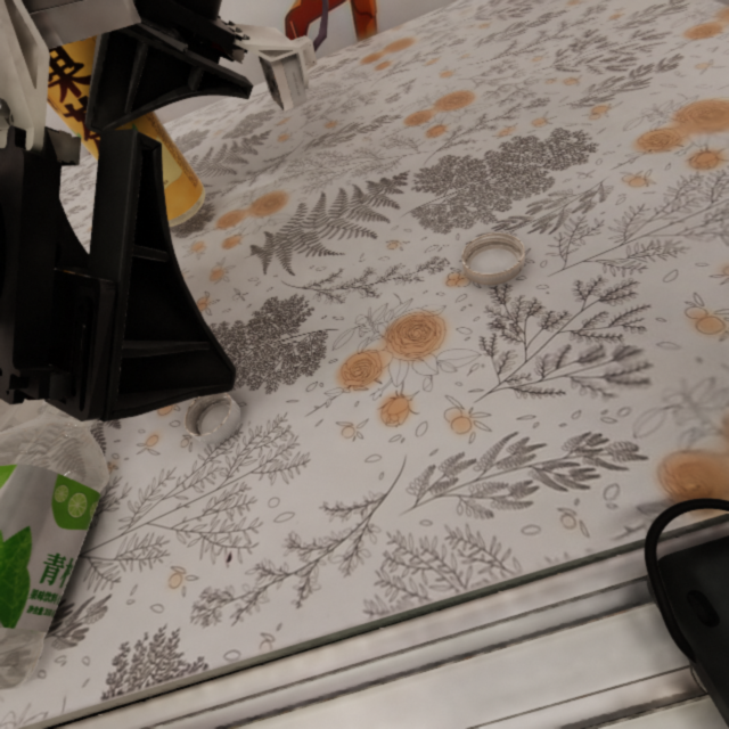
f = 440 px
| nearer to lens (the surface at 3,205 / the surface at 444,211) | the surface at 3,205 |
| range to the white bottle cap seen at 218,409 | 29.1 cm |
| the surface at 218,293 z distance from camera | 36.8 cm |
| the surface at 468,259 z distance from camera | 30.8 cm |
